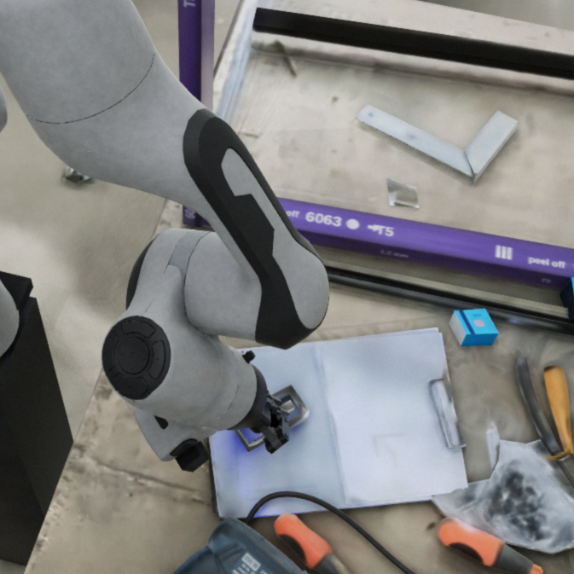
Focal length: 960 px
Camera-wise, the black cable near 287,494 or the purple profile near 518,266, which is closer?

The black cable.

From the camera, how far is pixel 217,563?

Around 1026 millimeters.

Tell me how far into the scene pixel 318,541 sits, measured from the camera.

Around 1075 millimeters.

Figure out the depth difference between pixel 463,544 and the closer pixel 74,95

Around 433 millimeters.

what depth is pixel 535,476 at

Around 1147 millimeters.

When you look at this picture and think about how far things are from the camera, which would you say is nearer, pixel 481,152 or pixel 234,496?

Pixel 234,496.

